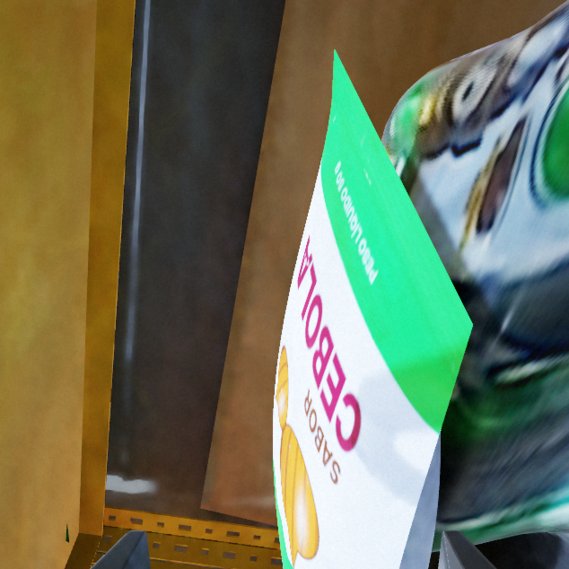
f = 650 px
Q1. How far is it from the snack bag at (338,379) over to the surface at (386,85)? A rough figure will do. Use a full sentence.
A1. The distance from the snack bag at (338,379) to the surface at (386,85) is 14 inches.

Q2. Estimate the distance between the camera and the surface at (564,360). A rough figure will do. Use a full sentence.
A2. The camera is separated from the surface at (564,360) by 6 inches.

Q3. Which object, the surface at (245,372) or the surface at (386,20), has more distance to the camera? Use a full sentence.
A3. Between the surface at (245,372) and the surface at (386,20), the object deeper in the scene is the surface at (245,372).

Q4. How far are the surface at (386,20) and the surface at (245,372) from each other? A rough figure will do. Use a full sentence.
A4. The 3D distance between the surface at (386,20) and the surface at (245,372) comes to 13 inches.

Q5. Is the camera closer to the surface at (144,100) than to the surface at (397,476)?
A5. nope

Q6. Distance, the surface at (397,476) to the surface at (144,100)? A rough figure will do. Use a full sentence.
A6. The direct distance between the surface at (397,476) and the surface at (144,100) works out to 17 inches.

